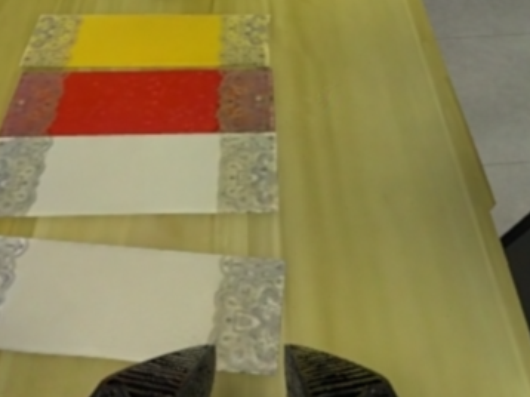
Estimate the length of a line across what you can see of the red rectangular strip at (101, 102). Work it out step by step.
Actual size ≈ 20.7 cm
Endpoints: (9, 104), (273, 100)
Apparent size = √((273 - 9)² + (104 - 100)²) = 264 px
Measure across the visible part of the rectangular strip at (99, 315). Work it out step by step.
Actual size ≈ 6.9 cm
Endpoints: (96, 356), (106, 244)
Apparent size = √((106 - 96)² + (356 - 244)²) = 112 px
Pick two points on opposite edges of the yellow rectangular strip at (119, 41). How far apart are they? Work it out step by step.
Actual size ≈ 20.7 cm
Endpoints: (29, 41), (267, 41)
Apparent size = 267 - 29 = 238 px
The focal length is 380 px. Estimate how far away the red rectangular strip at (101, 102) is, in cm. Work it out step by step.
Depth = focal length × actual size / apparent size = 380 × 20.7 / 264 = 29.8 cm
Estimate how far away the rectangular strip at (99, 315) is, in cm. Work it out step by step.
Depth = focal length × actual size / apparent size = 380 × 6.9 / 112 = 23.4 cm
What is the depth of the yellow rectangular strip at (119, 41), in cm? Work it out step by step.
Depth = focal length × actual size / apparent size = 380 × 20.7 / 238 = 33.1 cm
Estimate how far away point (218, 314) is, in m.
0.223
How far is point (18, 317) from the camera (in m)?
0.223
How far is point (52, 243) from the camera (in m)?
0.245
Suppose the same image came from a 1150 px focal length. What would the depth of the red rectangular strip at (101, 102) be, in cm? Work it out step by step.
Depth = focal length × actual size / apparent size = 1150 × 20.7 / 264 = 90.2 cm
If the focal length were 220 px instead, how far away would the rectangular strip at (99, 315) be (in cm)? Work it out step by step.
Depth = focal length × actual size / apparent size = 220 × 6.9 / 112 = 13.6 cm
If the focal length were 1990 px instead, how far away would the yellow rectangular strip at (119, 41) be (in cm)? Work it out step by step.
Depth = focal length × actual size / apparent size = 1990 × 20.7 / 238 = 173.1 cm
